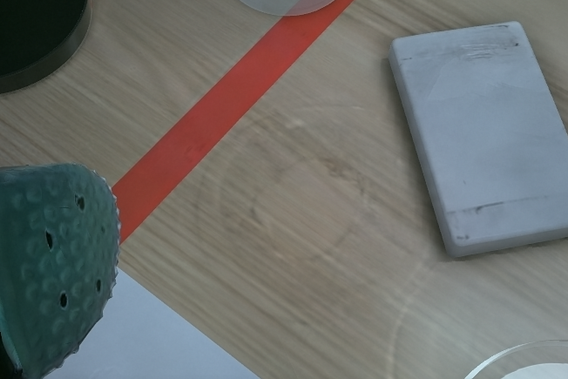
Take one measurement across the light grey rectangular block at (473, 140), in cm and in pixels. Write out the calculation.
Real size: about 6.3 cm
Edges: (418, 157), (559, 115)
Size in the image = sqrt((559 - 418)^2 + (157 - 115)^2) = 147 px
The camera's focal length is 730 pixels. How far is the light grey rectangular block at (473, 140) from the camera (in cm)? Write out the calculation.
Distance = focal length * real size / size in the image = 730 * 6.3 / 147 = 31.3 cm
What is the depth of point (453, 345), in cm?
27.3
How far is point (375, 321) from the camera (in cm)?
27.6
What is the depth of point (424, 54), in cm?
32.0
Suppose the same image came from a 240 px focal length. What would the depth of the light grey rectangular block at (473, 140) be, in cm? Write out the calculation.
Distance = focal length * real size / size in the image = 240 * 6.3 / 147 = 10.3 cm
